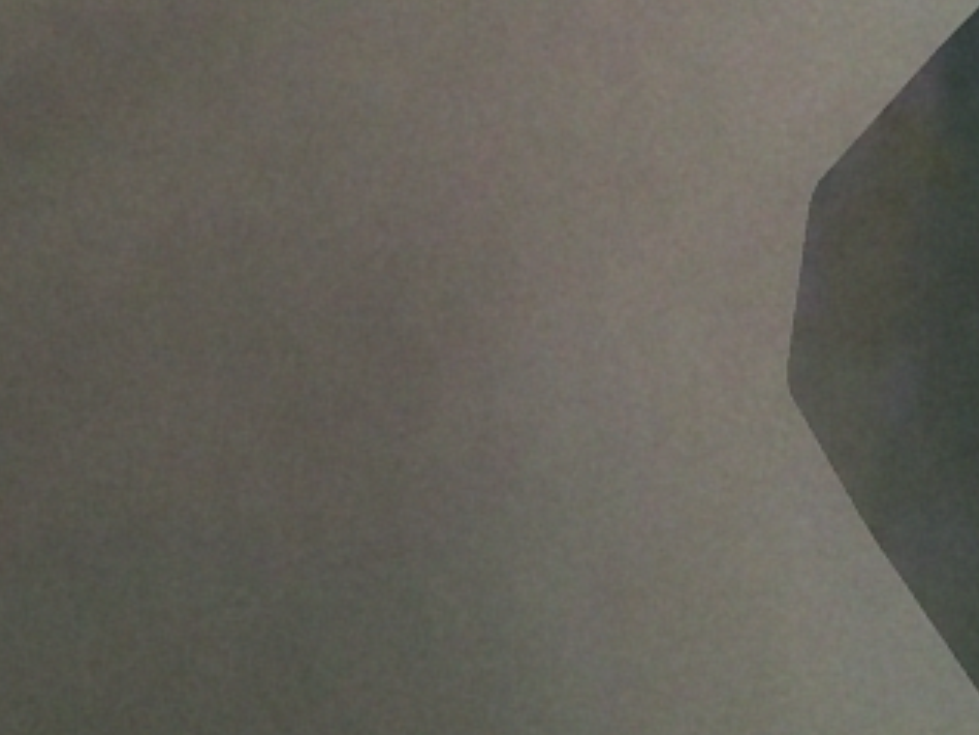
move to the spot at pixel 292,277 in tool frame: 0.1 centimetres right, 2.9 centimetres down, 6.1 centimetres forward
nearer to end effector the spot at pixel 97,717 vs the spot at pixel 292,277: The spot at pixel 292,277
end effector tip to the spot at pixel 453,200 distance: 6.4 centimetres
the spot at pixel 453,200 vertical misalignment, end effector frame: 2.0 centimetres down
